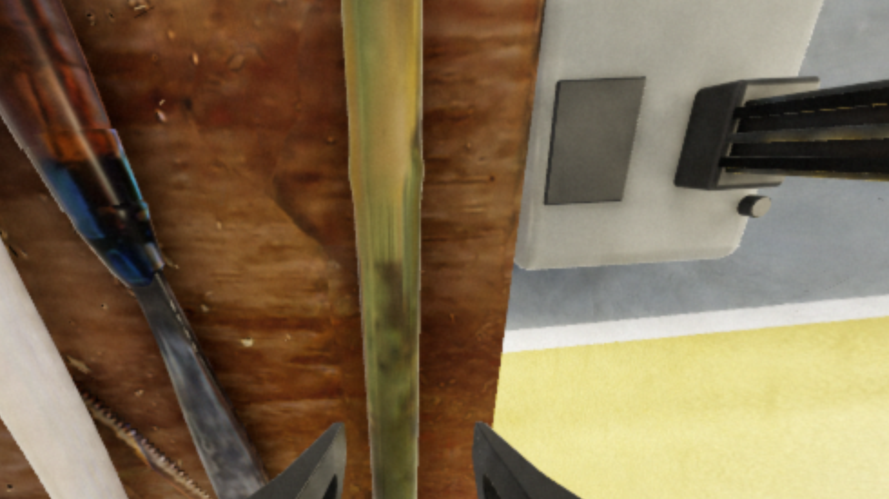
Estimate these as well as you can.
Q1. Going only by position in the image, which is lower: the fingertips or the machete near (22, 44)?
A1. the fingertips

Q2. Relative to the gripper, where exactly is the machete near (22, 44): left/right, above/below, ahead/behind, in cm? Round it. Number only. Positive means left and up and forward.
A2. 12, 12, 4

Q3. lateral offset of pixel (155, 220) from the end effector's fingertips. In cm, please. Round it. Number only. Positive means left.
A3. 11

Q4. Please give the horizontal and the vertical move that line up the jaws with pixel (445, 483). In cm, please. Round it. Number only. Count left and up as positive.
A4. -2, -11

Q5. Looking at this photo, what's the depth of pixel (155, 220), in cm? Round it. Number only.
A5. 15

